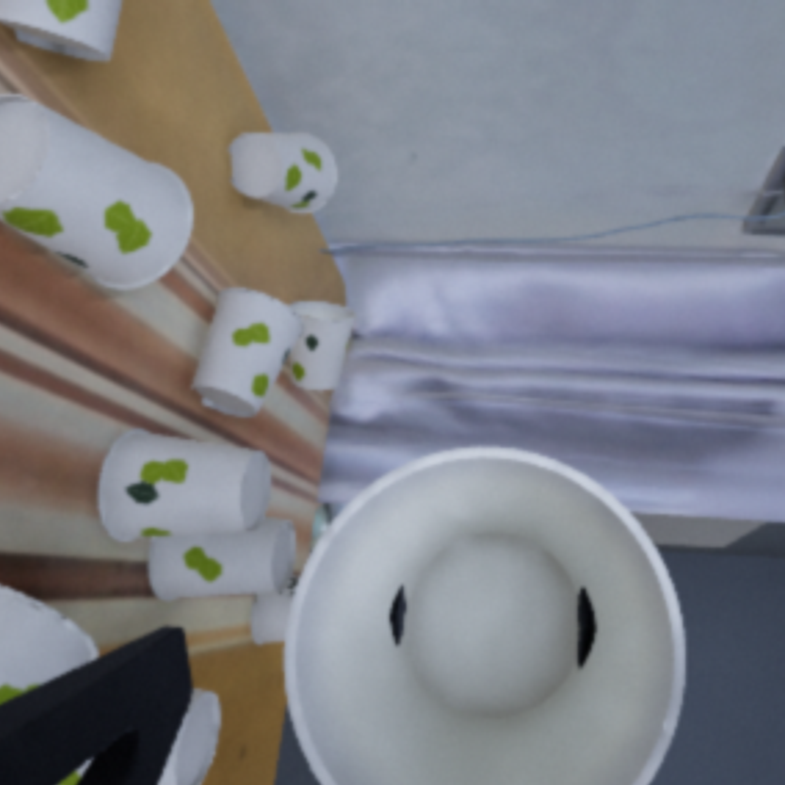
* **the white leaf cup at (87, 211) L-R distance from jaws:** Left: 19.8 centimetres.
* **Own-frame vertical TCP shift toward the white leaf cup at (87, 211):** Up.
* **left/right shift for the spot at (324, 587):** Left: 3.6 centimetres.
